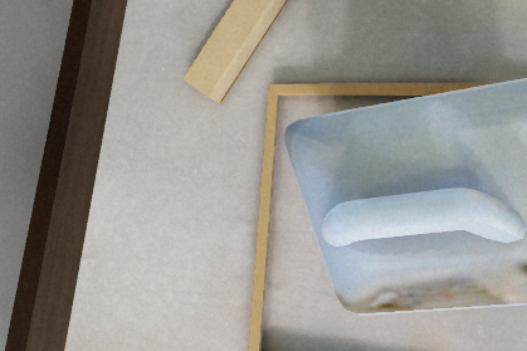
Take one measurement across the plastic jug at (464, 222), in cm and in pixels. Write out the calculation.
Real size ~ 12.5 cm
Endpoints: (442, 93), (480, 308)
Apparent size = sqrt((480 - 442)**2 + (308 - 93)**2) = 218 px
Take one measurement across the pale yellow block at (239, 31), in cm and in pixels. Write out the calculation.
Real size ~ 5.6 cm
Endpoints: (221, 19), (260, 44)
Apparent size = sqrt((260 - 221)**2 + (44 - 19)**2) = 46 px
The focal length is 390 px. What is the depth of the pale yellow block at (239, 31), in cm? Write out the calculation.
Distance = focal length * real size / apparent size = 390 * 5.6 / 46 = 47.5 cm
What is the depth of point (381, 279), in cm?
22.3
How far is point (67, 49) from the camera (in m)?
1.615
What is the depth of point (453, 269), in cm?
21.3
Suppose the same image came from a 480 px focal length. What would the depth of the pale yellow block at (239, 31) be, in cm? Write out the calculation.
Distance = focal length * real size / apparent size = 480 * 5.6 / 46 = 58.4 cm
